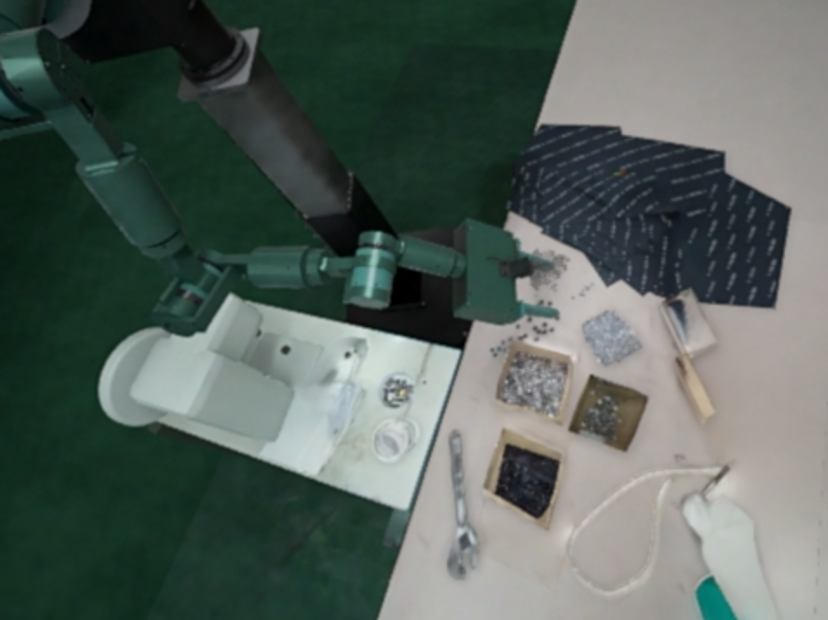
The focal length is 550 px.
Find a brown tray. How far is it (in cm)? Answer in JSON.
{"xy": [598, 383], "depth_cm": 127.9}
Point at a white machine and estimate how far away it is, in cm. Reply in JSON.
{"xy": [274, 392], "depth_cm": 135.4}
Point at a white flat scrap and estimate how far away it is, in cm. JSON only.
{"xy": [716, 518], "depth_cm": 111.7}
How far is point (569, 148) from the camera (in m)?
1.610
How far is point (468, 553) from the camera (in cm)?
119.0
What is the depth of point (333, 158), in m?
1.375
